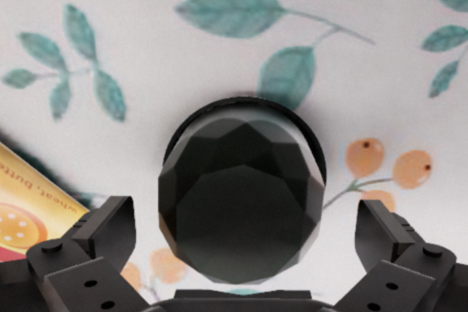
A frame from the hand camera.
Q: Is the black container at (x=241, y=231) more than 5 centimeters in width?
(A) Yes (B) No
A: (A)
